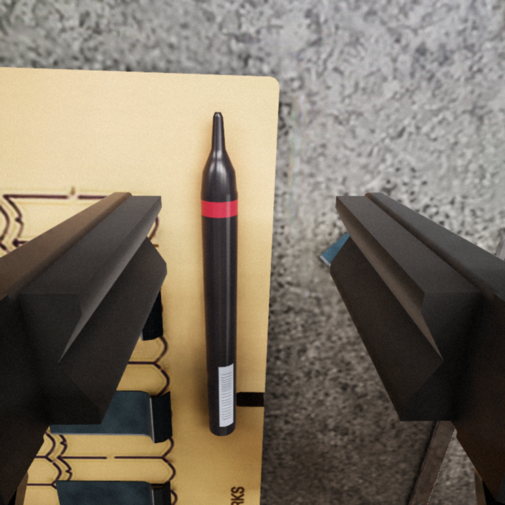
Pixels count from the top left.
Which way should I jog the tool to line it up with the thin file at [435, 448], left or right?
right
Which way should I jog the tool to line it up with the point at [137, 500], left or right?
left
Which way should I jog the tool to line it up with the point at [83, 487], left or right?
left
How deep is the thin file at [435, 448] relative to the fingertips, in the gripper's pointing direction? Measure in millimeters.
48 mm
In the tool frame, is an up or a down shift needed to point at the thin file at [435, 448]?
down
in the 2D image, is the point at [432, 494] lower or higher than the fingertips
lower
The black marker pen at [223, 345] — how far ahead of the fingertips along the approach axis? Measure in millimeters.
22 mm
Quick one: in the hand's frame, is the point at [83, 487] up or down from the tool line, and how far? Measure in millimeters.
down: 134 mm
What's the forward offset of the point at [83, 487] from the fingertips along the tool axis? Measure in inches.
1.2 in
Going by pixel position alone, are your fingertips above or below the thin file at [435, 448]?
above
